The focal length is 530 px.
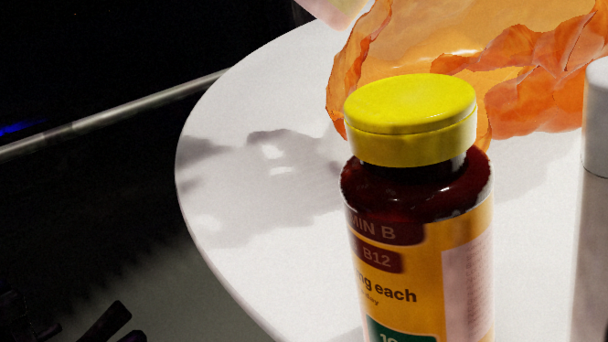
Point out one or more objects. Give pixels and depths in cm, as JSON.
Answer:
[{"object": "dark bottle", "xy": [391, 212], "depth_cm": 16.0}]

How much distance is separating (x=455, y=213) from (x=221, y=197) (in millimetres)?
217

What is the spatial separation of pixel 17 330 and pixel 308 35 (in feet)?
1.546

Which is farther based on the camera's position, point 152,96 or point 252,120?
point 152,96

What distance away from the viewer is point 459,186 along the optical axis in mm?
159

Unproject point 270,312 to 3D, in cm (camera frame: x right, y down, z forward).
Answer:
(-1.6, 6.6, 24.8)

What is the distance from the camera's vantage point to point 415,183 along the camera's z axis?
16.1 cm

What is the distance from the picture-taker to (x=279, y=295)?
10.11 inches

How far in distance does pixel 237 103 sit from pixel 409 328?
14.24 inches

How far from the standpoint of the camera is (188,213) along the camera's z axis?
0.341 meters

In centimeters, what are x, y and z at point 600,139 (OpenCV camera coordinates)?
(6.9, -0.7, 12.7)

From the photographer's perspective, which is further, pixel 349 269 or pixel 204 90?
pixel 204 90

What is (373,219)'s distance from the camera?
0.165 meters

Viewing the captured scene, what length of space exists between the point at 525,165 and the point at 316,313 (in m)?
0.165

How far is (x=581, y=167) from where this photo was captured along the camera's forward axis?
0.139 meters

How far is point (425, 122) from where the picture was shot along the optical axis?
0.149 metres

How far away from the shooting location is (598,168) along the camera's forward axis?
13.1 cm

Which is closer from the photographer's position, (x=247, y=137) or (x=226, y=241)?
(x=226, y=241)
